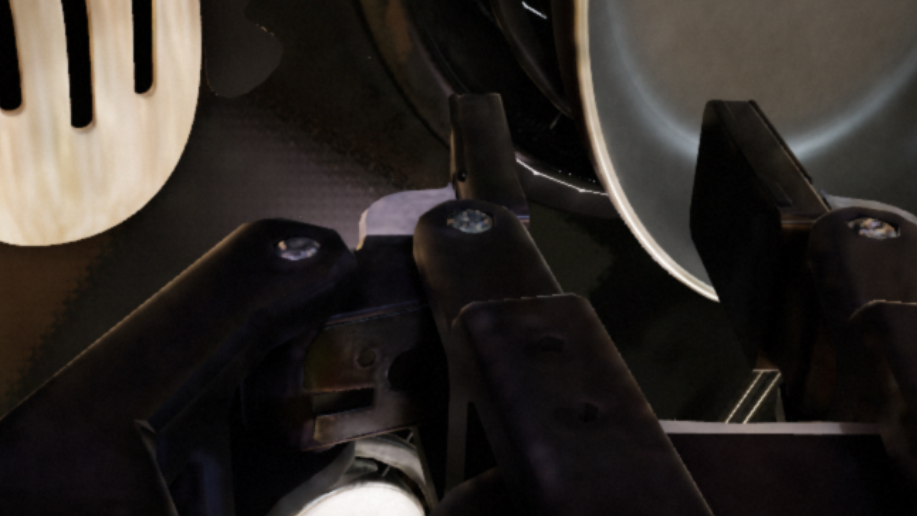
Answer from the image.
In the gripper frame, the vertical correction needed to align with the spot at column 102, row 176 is 38 millimeters down.
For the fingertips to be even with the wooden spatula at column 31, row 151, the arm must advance 70 millimeters.
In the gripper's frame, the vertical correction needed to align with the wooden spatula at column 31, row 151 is 30 millimeters down.
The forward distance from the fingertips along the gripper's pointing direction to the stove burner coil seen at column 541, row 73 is 123 millimeters.
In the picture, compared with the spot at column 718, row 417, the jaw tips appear higher.
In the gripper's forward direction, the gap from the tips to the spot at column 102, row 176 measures 75 millimeters.
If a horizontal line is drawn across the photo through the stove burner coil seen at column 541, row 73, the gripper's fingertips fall below it.
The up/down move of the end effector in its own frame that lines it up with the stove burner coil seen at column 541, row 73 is 33 millimeters down.
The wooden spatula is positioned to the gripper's left.
